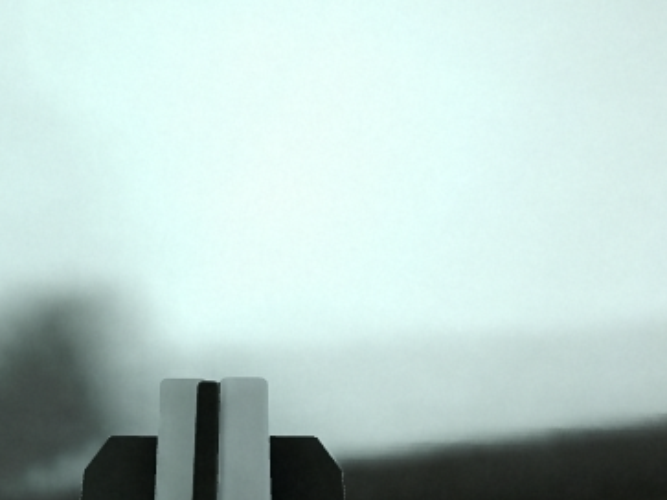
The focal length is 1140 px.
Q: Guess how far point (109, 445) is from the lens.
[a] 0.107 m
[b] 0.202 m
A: a
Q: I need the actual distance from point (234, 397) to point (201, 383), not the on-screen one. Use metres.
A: 0.004 m
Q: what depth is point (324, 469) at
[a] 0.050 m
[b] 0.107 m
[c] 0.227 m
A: b
